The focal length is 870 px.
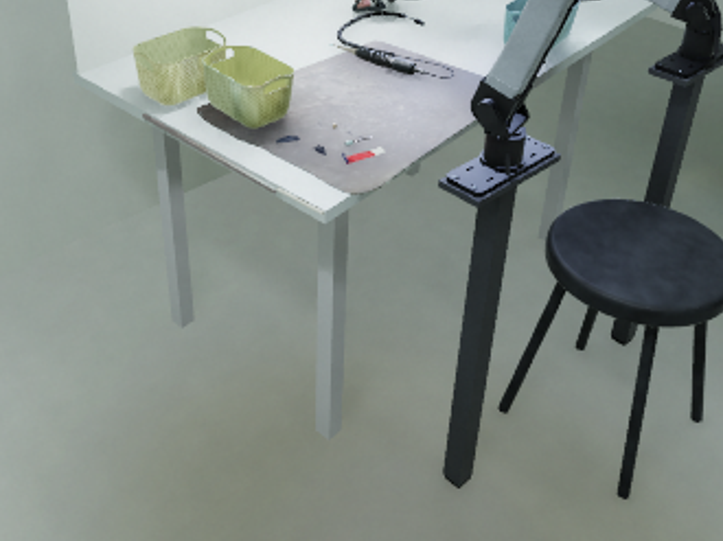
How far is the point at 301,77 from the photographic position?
1.644m

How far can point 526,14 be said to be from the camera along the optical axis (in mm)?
1199

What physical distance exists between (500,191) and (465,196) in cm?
5.9

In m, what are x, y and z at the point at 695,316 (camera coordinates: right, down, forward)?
(0.594, 0.076, 1.604)

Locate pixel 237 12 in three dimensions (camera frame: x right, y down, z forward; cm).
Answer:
(-27.8, -58.1, 188.7)

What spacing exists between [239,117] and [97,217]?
3.677 feet

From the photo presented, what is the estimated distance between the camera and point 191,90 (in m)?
1.543

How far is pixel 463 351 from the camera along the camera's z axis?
163.1cm

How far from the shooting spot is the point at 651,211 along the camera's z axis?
71.85 inches

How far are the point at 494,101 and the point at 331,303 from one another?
22.15 inches

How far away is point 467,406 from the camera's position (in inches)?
66.65

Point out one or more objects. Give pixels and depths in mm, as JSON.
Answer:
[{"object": "green woven basket", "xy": [253, 104], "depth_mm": 1435}, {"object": "brown-gray mat", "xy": [373, 90], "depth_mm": 1610}]

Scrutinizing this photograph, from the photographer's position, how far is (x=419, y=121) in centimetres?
152.3

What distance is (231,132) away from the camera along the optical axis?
146.9 cm

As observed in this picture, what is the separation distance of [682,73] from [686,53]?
2.97 inches
